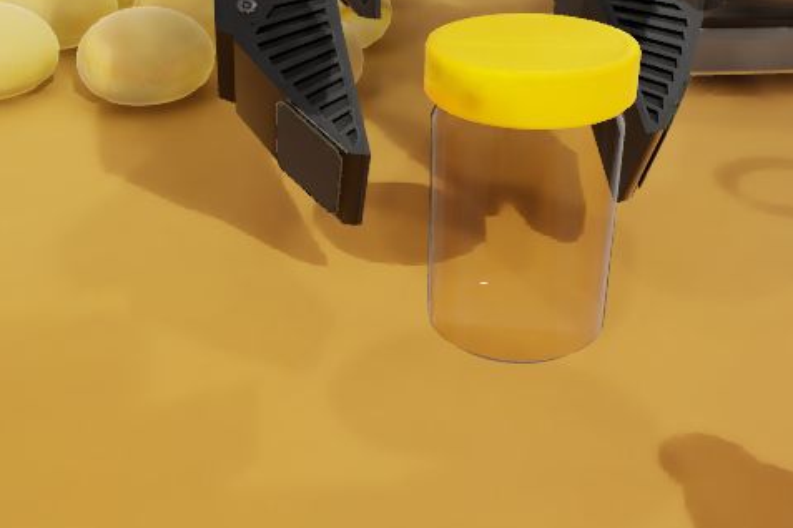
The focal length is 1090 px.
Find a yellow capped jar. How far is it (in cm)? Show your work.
Pixel: (516, 220)
Opposite edges: (429, 232), (613, 240)
Size in the image = √((613 − 429)² + (240 − 232)²) = 184 px
Real size ≈ 4.0 cm
Depth = focal length × real size / size in the image = 1090 × 4.0 / 184 = 23.7 cm
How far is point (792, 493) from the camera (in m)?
0.203
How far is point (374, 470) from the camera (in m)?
0.209
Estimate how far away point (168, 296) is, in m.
0.269
